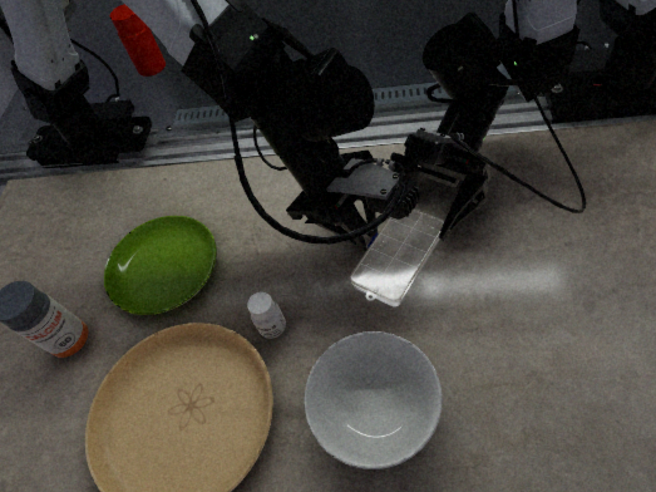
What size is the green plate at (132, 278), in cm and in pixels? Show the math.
Physical size ~ 15.2 cm
Edges: (118, 307), (201, 223)
Size in the image = sqrt((201 - 118)**2 + (307 - 223)**2) = 118 px
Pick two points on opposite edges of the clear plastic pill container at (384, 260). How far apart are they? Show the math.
Physical size ~ 7.4 cm
Edges: (370, 238), (421, 269)
Size in the image = sqrt((421 - 370)**2 + (269 - 238)**2) = 60 px
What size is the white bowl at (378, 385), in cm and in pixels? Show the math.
Physical size ~ 12.9 cm
Edges: (303, 400), (442, 400)
Size in the image = 442 - 303 = 139 px
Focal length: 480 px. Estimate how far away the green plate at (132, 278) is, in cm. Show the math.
Distance = focal length * physical size / size in the image = 480 * 15.2 / 118 = 61.8 cm
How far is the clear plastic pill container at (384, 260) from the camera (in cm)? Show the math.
Distance = focal length * physical size / size in the image = 480 * 7.4 / 60 = 59.2 cm
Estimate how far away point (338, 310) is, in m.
0.56
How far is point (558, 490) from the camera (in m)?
0.43
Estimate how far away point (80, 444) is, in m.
0.52
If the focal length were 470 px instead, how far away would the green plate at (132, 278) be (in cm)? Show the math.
Distance = focal length * physical size / size in the image = 470 * 15.2 / 118 = 60.5 cm
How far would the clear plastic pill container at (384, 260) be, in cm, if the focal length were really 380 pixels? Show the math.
Distance = focal length * physical size / size in the image = 380 * 7.4 / 60 = 46.9 cm
